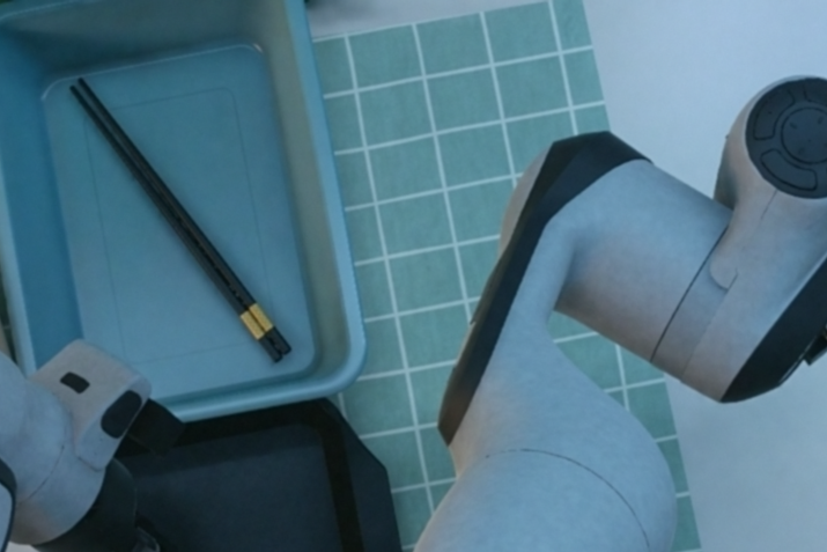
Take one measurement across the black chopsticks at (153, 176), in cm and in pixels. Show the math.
Actual size ≈ 24.2 cm
Edge pixels: (78, 78), (288, 352)
Size in pixels = sqrt((288 - 78)^2 + (352 - 78)^2) = 345 px
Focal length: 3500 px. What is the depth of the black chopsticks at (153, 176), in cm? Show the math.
Distance from the camera = focal length * actual size / size in pixels = 3500 * 24.2 / 345 = 245.5 cm
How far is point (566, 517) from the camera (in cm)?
165.9
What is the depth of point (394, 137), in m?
2.409
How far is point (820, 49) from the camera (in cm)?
240.7
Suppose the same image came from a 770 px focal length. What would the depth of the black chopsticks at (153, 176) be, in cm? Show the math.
Distance from the camera = focal length * actual size / size in pixels = 770 * 24.2 / 345 = 54.0 cm
